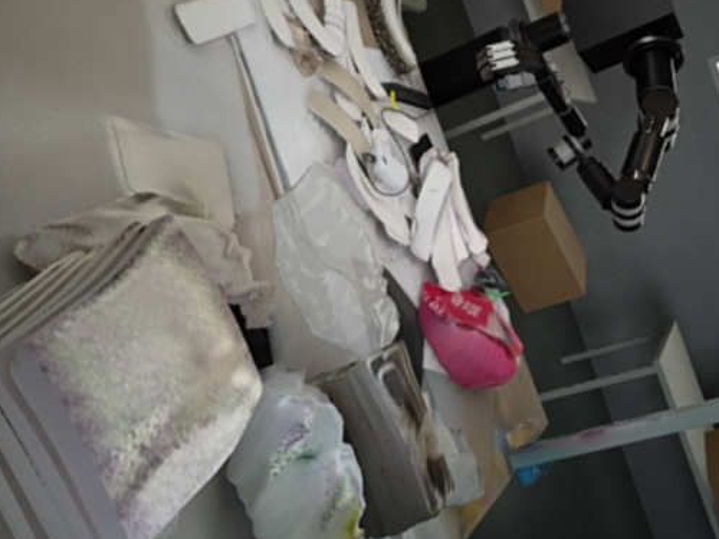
line length the clear plastic bag at (x=365, y=316) to the off-white rounded strips at (x=458, y=201) (feet) = 2.2
camera depth of the off-white rounded strips at (x=458, y=201) (feet) = 6.5
the clear plastic bag at (x=365, y=316) vs the spot at pixel (x=350, y=7) closest = clear plastic bag at (x=365, y=316)
depth to the spot at pixel (x=383, y=7) (feet) = 6.7
